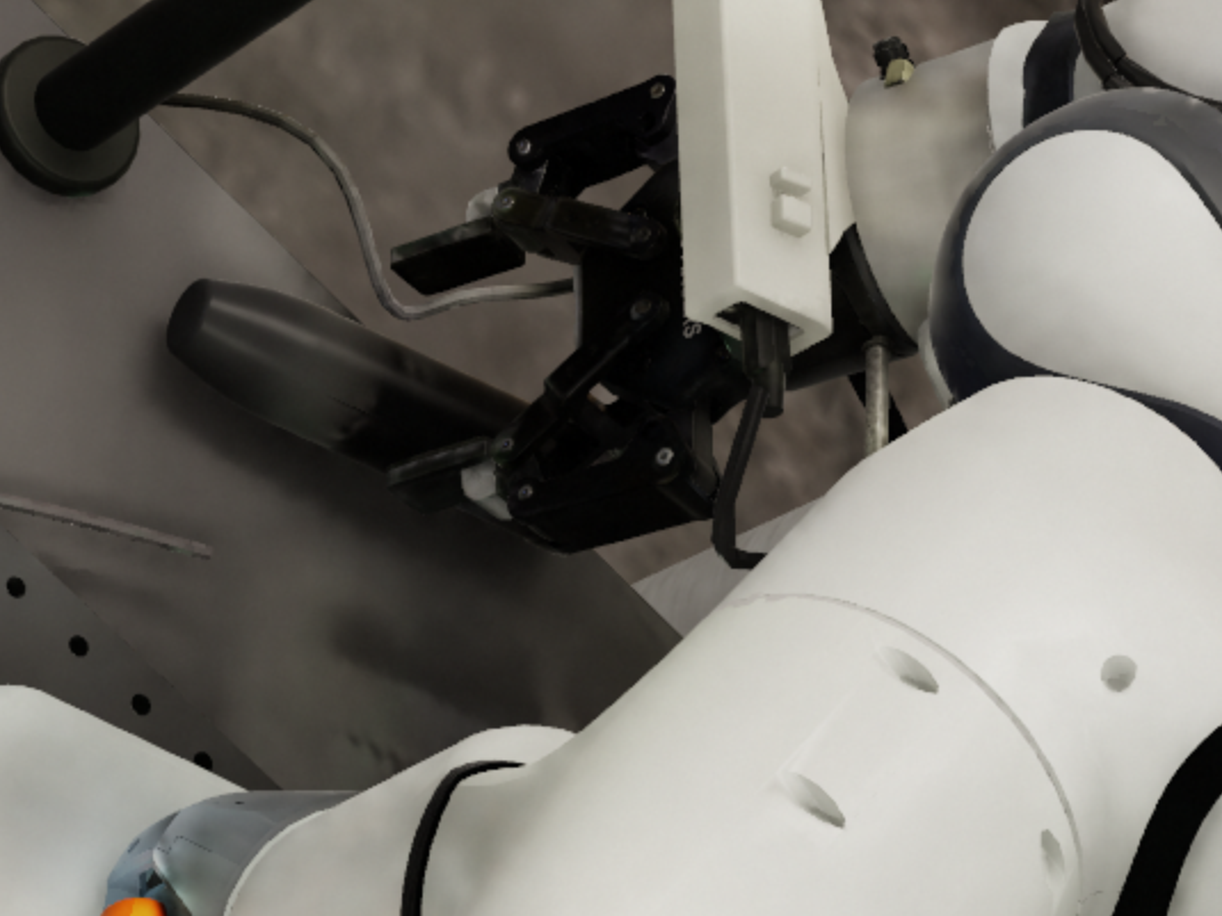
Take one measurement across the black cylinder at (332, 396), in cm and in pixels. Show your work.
True size ≈ 3.8 cm
Edge pixels: (312, 441), (365, 327)
Size in pixels = sqrt((365 - 312)^2 + (441 - 327)^2) = 126 px
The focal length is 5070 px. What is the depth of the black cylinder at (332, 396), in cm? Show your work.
Depth = focal length * true size / size in pixels = 5070 * 3.8 / 126 = 152.9 cm
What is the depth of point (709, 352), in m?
1.469
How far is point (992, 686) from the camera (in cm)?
110.3
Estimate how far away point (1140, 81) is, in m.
1.374
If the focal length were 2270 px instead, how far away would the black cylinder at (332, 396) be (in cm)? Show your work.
Depth = focal length * true size / size in pixels = 2270 * 3.8 / 126 = 68.5 cm
